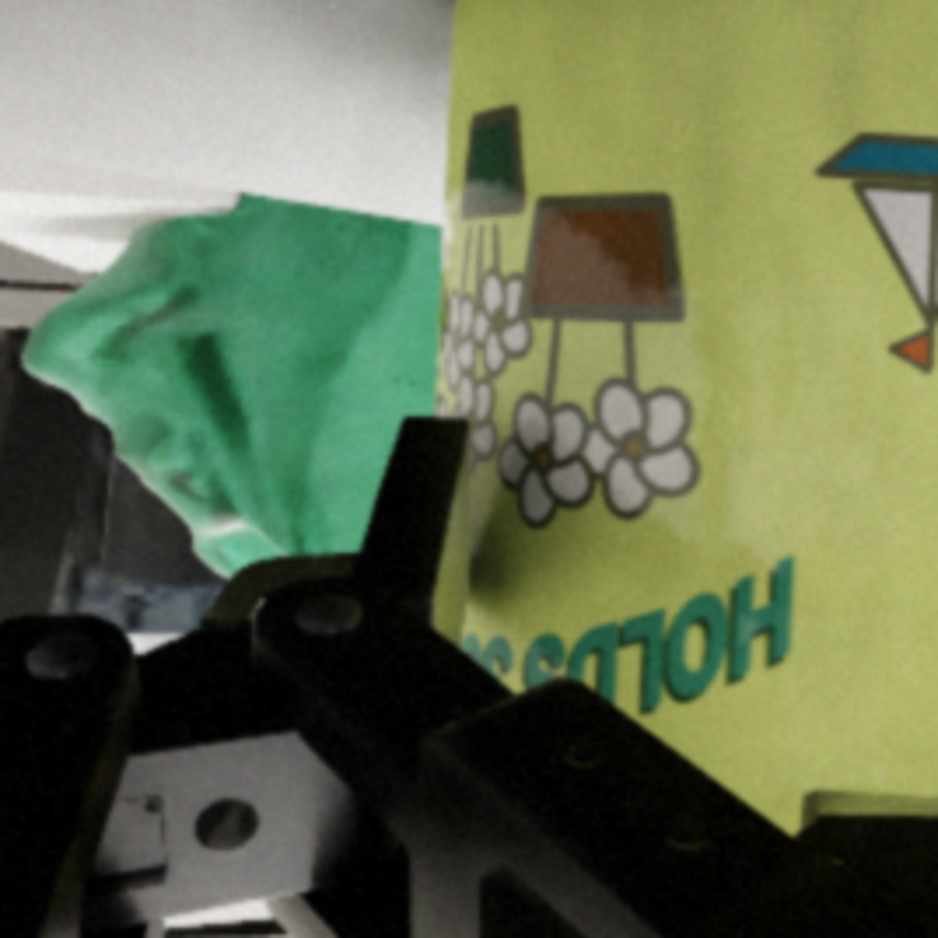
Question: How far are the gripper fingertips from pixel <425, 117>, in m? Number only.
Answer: 0.137

